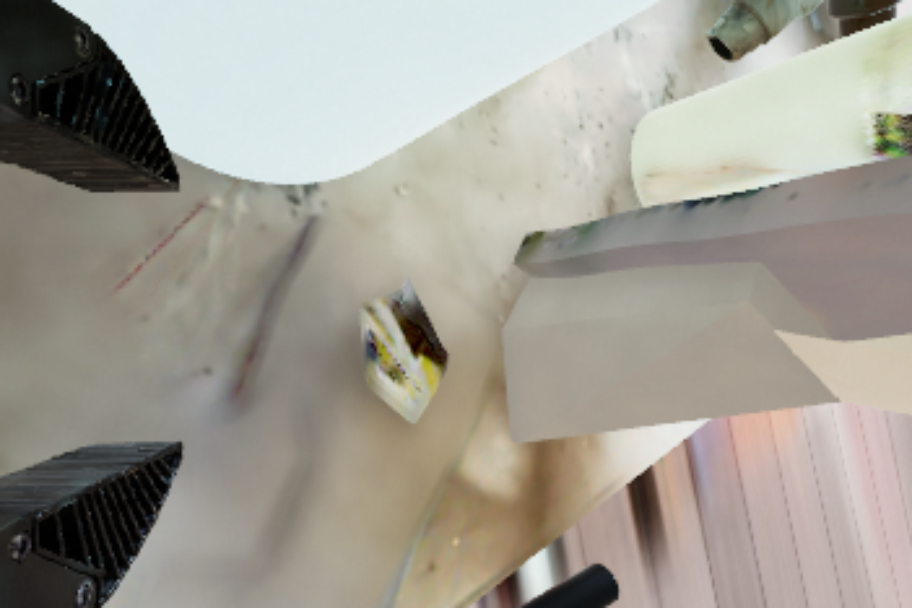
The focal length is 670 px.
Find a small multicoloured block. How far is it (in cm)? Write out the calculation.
Location: (414, 375)
Opposite edges: (373, 299), (425, 404)
Apparent span = sqrt((425 - 373)**2 + (404 - 299)**2) = 117 px
True span ~ 5.0 cm
Distance = focal length * true span / apparent span = 670 * 5.0 / 117 = 28.6 cm
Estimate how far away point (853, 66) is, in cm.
28.9
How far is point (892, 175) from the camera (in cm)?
18.4
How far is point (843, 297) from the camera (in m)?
0.23
